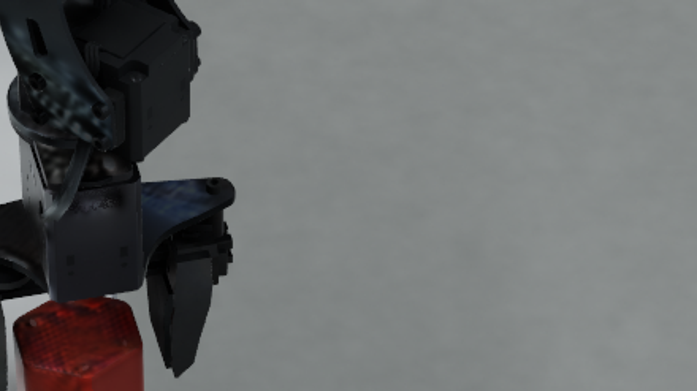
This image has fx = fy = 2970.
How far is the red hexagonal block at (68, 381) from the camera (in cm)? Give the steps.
Real size ~ 4.2 cm
Edges: (17, 385), (143, 376)
Size in pixels = sqrt((143 - 17)**2 + (385 - 376)**2) = 126 px
Depth = focal length * real size / size in pixels = 2970 * 4.2 / 126 = 99.0 cm
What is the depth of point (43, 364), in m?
0.958
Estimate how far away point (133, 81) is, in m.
0.861
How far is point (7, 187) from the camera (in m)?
1.084
